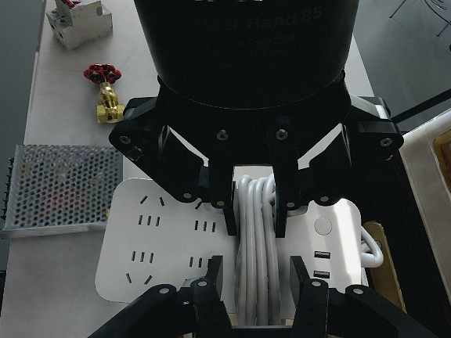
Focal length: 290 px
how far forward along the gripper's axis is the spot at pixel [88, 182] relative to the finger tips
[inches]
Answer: 5.3in.
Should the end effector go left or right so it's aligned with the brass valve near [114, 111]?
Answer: Left.
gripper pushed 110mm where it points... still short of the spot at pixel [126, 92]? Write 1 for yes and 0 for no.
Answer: 1
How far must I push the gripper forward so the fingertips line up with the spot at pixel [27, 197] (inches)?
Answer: 4.3in.
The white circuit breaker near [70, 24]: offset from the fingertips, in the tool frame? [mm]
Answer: 248mm to the left / 239mm up / 228mm forward.
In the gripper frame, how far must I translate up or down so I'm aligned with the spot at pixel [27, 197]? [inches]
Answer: 1.0in up.
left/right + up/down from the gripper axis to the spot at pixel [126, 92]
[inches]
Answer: 7.4in to the left / 6.0in up.
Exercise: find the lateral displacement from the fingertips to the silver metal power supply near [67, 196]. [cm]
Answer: 20.1cm to the left.
